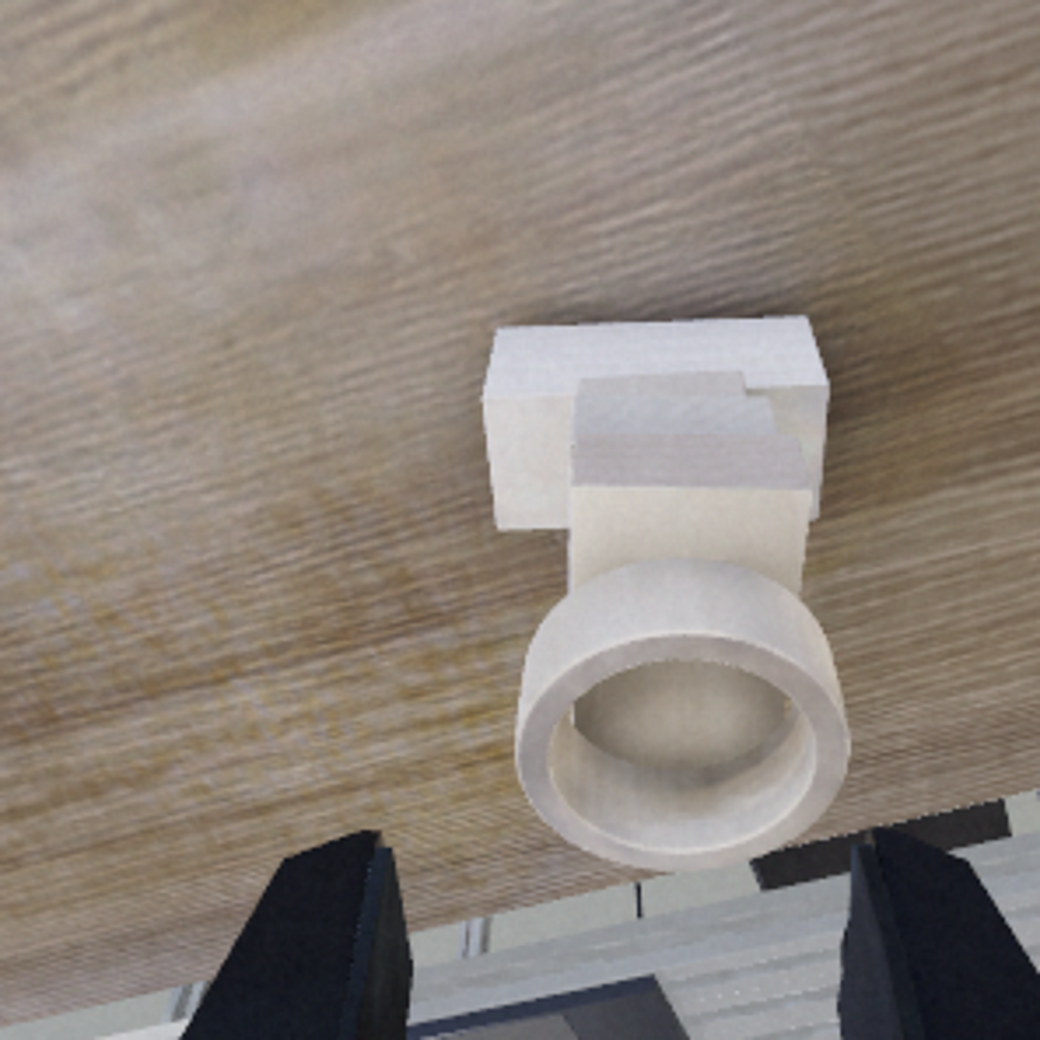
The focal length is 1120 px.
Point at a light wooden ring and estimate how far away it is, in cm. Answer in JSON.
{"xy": [719, 821], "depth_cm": 15.3}
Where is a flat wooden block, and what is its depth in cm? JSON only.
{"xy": [723, 520], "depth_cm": 13.9}
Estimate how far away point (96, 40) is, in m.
0.19
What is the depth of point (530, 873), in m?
0.32
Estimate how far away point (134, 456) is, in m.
0.24
